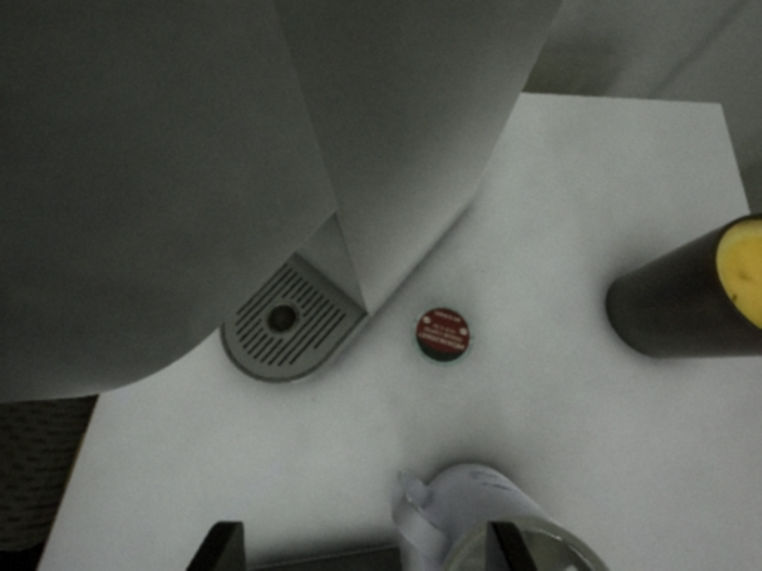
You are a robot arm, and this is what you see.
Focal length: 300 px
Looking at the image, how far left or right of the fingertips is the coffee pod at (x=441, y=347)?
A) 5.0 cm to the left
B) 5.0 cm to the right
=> B) 5.0 cm to the right
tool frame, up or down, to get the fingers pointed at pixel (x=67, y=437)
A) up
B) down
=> B) down
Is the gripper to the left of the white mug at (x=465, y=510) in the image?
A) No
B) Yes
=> B) Yes
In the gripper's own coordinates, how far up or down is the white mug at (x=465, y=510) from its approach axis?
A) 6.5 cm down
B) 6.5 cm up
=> A) 6.5 cm down
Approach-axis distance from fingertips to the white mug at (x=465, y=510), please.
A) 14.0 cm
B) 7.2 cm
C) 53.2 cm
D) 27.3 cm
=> B) 7.2 cm
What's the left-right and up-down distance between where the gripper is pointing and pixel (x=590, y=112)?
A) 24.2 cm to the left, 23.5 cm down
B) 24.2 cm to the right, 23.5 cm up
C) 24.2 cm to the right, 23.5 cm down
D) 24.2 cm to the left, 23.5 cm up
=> B) 24.2 cm to the right, 23.5 cm up
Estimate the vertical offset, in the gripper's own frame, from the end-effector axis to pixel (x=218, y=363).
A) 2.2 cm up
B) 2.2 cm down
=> B) 2.2 cm down
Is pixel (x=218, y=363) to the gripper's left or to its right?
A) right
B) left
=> B) left
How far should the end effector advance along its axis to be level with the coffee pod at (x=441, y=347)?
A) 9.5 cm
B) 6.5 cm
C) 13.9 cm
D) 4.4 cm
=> C) 13.9 cm
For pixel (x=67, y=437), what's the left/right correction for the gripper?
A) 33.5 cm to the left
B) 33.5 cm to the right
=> A) 33.5 cm to the left
